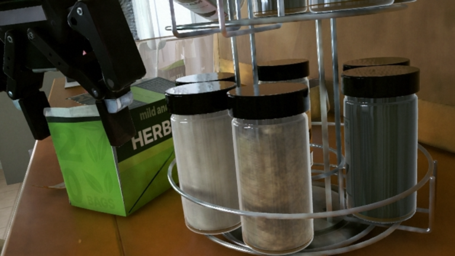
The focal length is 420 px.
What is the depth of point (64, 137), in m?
0.340
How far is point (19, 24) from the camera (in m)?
0.293
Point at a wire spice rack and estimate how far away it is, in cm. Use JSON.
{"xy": [346, 229], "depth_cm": 26.9}
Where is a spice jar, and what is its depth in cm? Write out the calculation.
Location: (381, 116)
Endpoints: (344, 138), (417, 134)
Size in pixels = sqrt((417 - 344)^2 + (138 - 134)^2) = 73 px
True size ≈ 4.2 cm
Distance = focal length * true size / size in pixels = 420 * 4.2 / 73 = 24.2 cm
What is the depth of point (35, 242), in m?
0.317
